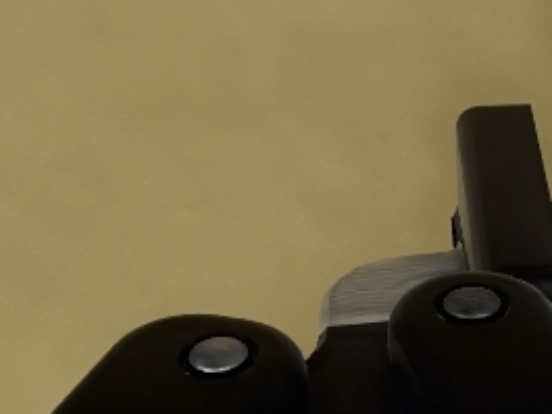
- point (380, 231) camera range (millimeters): 214
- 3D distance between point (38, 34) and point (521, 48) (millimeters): 56
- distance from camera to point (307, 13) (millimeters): 198
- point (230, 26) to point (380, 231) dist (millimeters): 34
